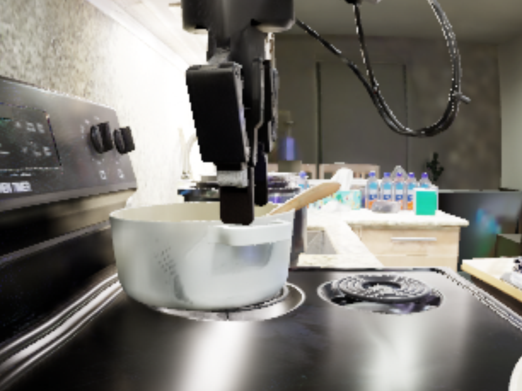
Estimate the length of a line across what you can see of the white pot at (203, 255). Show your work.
Physical size ≈ 21.5 cm
Opposite edges: (114, 256), (289, 256)
Size in pixels = 289 - 114 = 175 px
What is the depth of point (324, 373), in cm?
36.0
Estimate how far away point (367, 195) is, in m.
2.11
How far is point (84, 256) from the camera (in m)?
0.64
